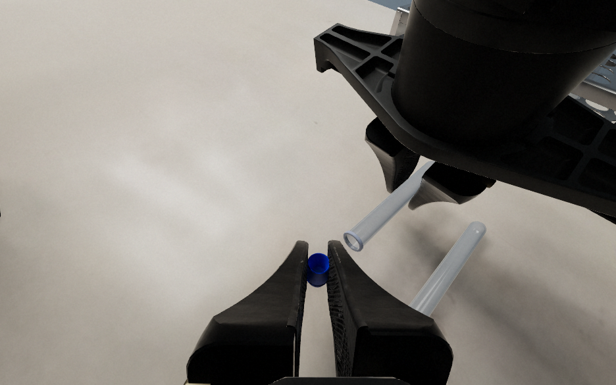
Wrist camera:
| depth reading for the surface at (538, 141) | 7.5 cm |
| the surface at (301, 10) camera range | 46.5 cm |
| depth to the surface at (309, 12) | 46.4 cm |
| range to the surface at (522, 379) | 13.3 cm |
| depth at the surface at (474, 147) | 7.8 cm |
